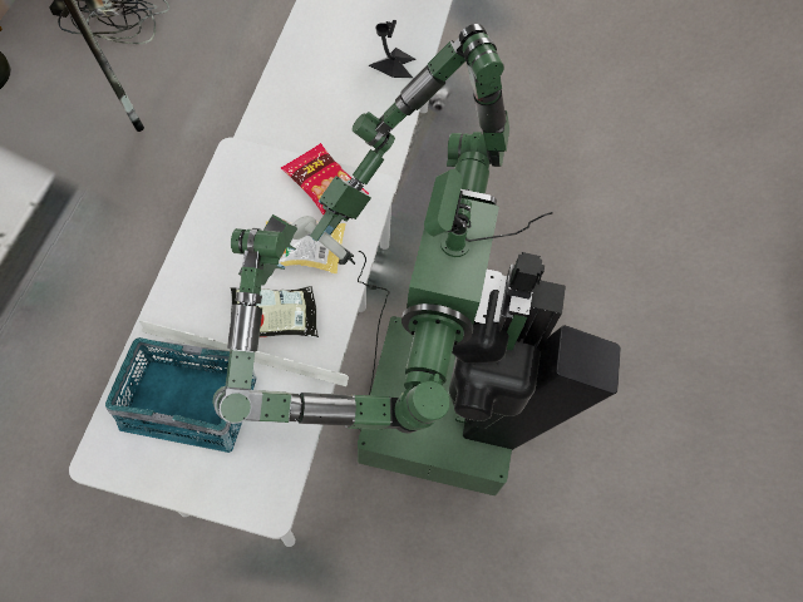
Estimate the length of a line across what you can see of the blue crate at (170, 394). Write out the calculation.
Physical size ≈ 25.9 cm
Opposite edges: (168, 441), (187, 345)
Apparent size = sqrt((187 - 168)^2 + (441 - 345)^2) = 98 px
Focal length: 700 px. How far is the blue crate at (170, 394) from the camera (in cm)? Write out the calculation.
Distance from the camera = focal length * physical size / apparent size = 700 * 25.9 / 98 = 185.0 cm
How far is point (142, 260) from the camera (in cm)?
291.5
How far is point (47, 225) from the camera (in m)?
2.973
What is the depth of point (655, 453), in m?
2.629
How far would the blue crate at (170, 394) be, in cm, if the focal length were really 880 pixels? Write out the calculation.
Distance from the camera = focal length * physical size / apparent size = 880 * 25.9 / 98 = 232.6 cm
